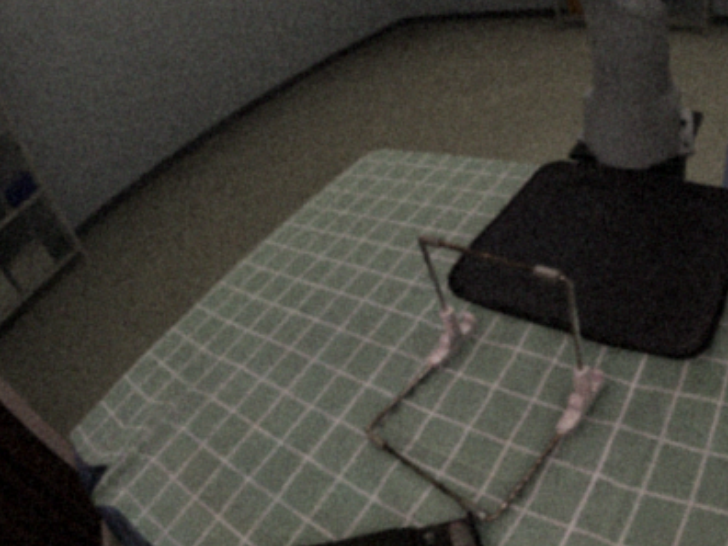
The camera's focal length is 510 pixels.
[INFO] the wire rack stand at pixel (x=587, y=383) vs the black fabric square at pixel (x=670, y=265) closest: wire rack stand
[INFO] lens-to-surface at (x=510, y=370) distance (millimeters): 443
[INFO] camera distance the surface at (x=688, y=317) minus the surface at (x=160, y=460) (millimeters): -99
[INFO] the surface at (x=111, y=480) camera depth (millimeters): 486
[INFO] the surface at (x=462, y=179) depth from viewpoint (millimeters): 726
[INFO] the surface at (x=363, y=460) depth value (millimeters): 426
